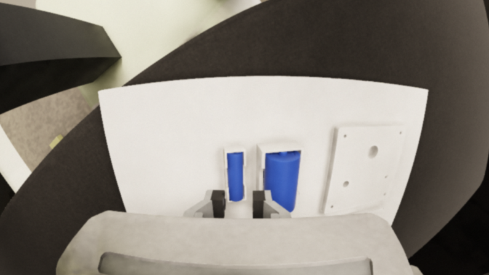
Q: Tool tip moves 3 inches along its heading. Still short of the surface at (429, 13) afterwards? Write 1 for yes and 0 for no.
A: 1
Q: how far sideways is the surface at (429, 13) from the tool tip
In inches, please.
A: Right by 9.9 inches
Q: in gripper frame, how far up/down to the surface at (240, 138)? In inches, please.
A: Up by 1.5 inches
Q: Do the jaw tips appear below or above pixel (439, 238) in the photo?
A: Above
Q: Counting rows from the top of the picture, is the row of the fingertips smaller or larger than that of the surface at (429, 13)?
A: Larger
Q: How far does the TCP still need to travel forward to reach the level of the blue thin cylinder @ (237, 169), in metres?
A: 0.023 metres
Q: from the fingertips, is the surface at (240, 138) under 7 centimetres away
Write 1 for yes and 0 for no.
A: 1
